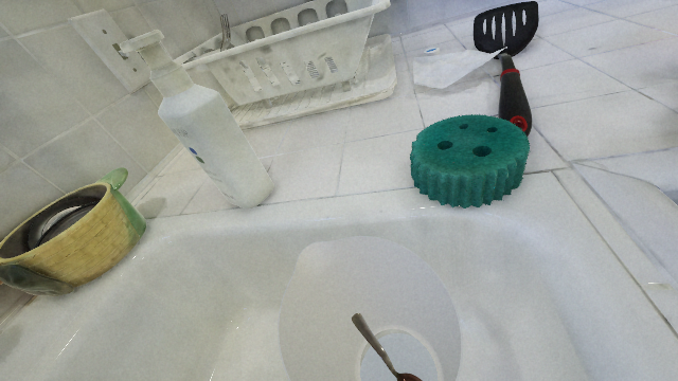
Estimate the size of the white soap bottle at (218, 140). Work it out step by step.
Actual size ≈ 13.8 cm
Endpoints: (180, 93), (264, 197)
Size in pixels = sqrt((264 - 180)^2 + (197 - 93)^2) = 134 px
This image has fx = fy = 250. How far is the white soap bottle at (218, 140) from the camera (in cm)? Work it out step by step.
Distance from the camera = focal length * actual size / size in pixels = 250 * 13.8 / 134 = 25.7 cm
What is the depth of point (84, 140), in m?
0.37
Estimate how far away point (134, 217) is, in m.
0.32
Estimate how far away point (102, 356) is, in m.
0.26
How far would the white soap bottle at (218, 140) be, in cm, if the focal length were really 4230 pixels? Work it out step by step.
Distance from the camera = focal length * actual size / size in pixels = 4230 * 13.8 / 134 = 435.6 cm
